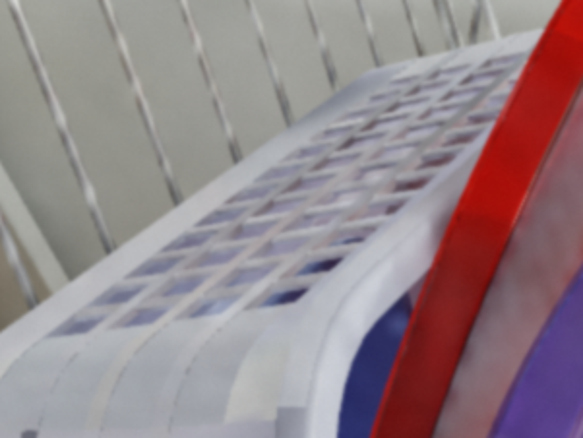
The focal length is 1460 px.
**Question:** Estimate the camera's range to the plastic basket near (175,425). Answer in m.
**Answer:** 0.261 metres

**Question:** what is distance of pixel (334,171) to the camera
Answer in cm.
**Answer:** 36.2 centimetres

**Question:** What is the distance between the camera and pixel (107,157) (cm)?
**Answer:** 113.9 centimetres

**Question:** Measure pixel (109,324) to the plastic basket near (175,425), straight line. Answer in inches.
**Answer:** 1.9 inches

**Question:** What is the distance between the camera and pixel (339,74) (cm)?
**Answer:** 99.4 centimetres

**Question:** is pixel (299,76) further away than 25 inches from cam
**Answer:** yes

